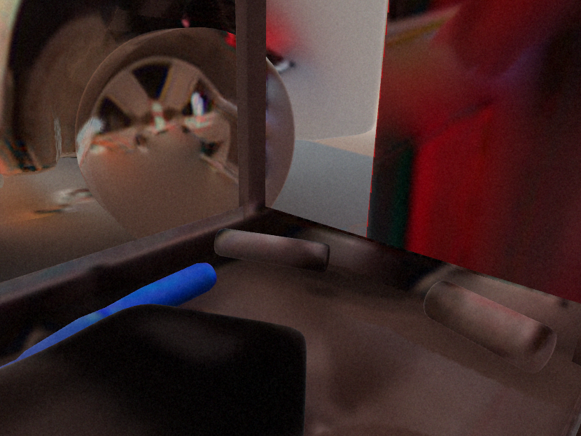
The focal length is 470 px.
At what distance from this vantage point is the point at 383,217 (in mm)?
635

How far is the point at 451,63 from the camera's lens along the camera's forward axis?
515 mm

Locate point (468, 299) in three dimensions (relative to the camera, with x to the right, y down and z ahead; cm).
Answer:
(15.0, 6.9, 40.3)

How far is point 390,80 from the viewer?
0.582 m

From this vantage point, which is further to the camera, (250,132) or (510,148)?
(250,132)

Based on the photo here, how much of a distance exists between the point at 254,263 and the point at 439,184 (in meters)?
0.235

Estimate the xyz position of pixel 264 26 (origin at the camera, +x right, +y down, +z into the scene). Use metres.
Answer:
(-0.030, -0.215, 0.530)

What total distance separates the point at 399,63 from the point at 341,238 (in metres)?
0.222

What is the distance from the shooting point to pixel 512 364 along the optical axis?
375 millimetres

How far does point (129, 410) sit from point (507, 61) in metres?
0.456

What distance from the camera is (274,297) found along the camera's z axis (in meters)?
0.471

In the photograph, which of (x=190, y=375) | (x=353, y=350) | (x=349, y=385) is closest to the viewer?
(x=190, y=375)

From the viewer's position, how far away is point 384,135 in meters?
0.605

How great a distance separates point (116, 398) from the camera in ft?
0.634

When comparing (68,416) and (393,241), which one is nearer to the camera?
(68,416)

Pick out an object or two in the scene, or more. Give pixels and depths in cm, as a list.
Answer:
- grey-brown cylinder (229, 242): 53.5 cm

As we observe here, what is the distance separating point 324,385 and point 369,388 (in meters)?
0.034

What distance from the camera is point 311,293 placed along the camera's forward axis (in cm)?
48.1
